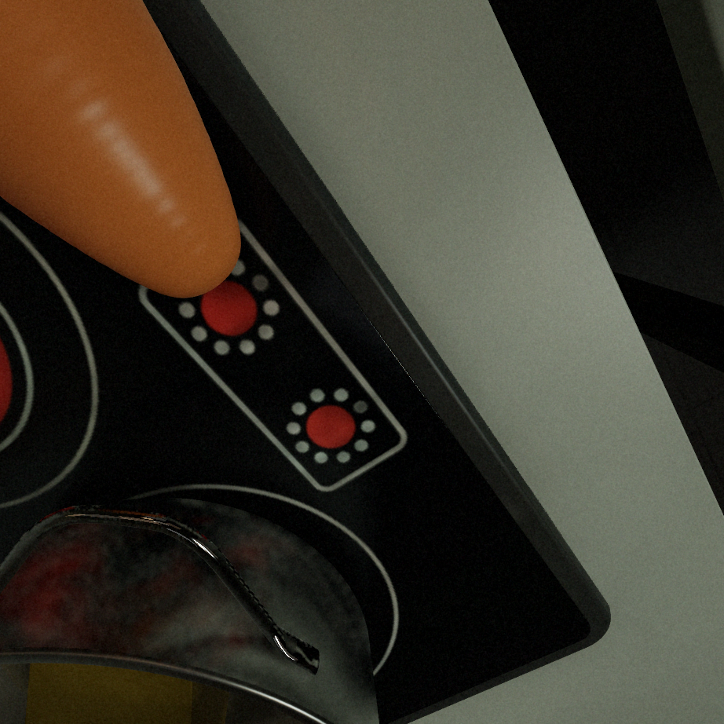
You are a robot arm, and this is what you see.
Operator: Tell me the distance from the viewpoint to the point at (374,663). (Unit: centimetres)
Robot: Around 14.1 cm
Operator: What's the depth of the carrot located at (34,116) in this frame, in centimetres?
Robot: Around 5.5 cm
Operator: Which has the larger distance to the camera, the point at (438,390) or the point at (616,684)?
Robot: The point at (616,684)
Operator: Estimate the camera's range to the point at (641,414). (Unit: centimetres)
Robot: Around 11.6 cm
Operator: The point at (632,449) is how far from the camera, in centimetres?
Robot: Around 12.0 cm
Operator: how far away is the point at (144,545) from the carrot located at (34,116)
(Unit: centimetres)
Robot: Around 7.7 cm
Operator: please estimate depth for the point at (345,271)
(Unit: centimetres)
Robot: Around 9.7 cm
